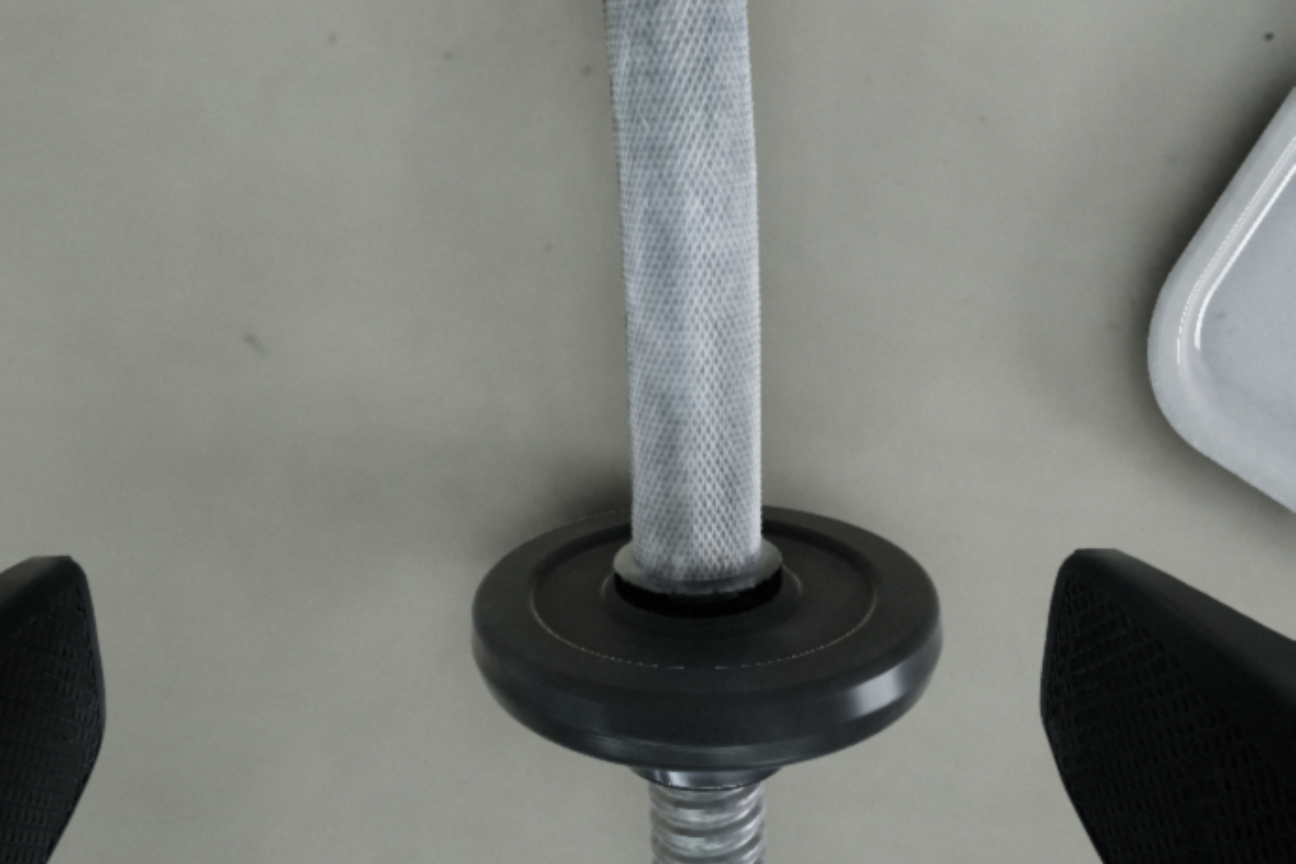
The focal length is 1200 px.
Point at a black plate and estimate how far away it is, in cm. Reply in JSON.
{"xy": [784, 705], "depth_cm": 19.5}
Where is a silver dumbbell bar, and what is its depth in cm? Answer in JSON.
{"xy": [665, 119], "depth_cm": 20.6}
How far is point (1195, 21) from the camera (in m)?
0.274
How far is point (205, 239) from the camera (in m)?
0.258
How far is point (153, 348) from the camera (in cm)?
26.2
